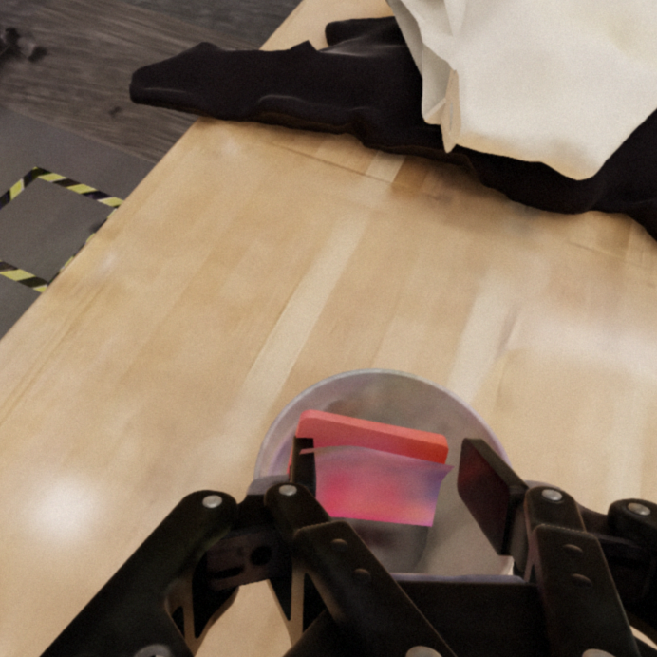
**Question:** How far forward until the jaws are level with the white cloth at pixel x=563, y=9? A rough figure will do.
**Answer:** Around 10 in to go.

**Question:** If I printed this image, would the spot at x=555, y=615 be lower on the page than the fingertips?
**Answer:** Yes.

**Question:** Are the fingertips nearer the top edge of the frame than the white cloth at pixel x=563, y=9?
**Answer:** No.

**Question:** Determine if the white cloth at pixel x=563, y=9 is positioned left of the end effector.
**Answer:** No

